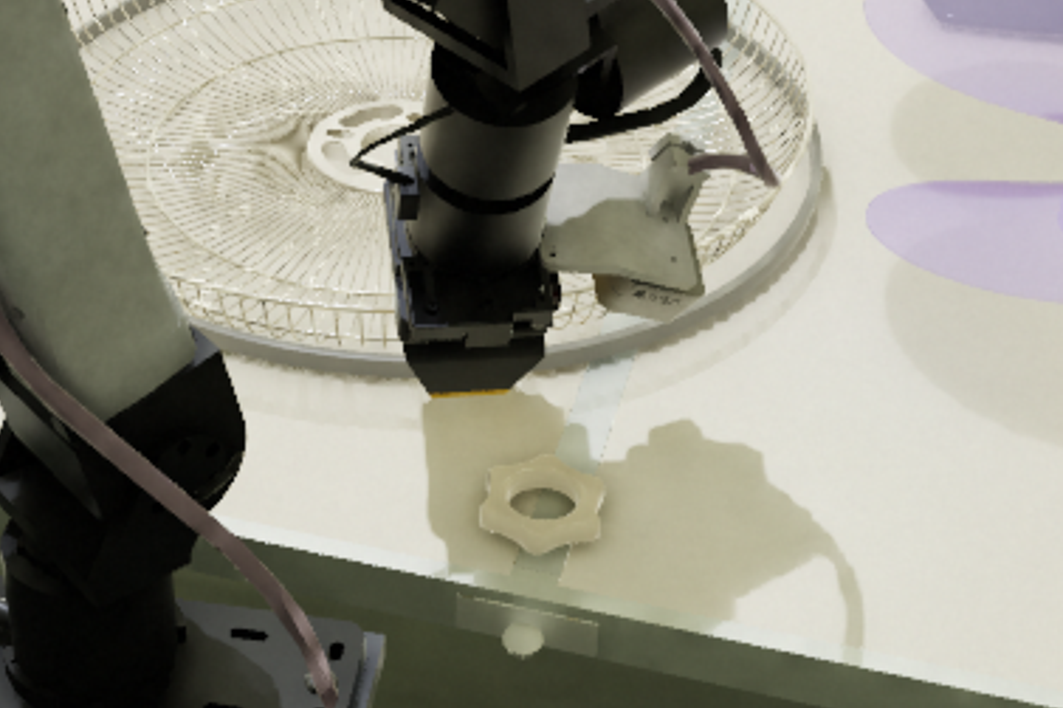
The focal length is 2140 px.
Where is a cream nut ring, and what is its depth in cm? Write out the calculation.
Position in the image: (542, 534)
Edge pixels: (486, 499), (597, 510)
Span in pixels = sqrt((597 - 486)^2 + (510 - 499)^2) = 112 px
True span: about 4.7 cm
Depth = focal length * true span / span in pixels = 2140 * 4.7 / 112 = 89.8 cm
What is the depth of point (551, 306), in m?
0.871
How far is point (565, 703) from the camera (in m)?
1.559
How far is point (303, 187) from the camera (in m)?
1.136
